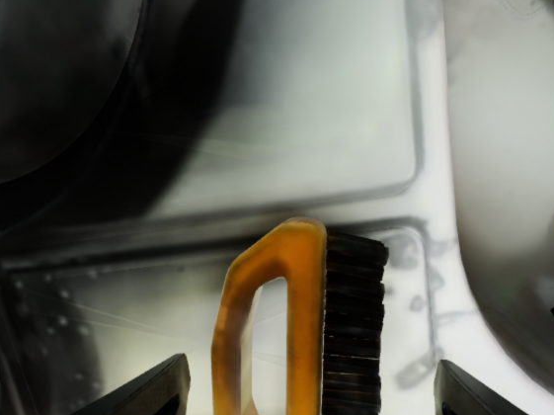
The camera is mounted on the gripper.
In the left-right direction, the point at (x=56, y=76) is displaced from the claw by 0.07 m to the left.
In the camera picture, the jaws need to travel toward the point at (x=56, y=76) by going up.
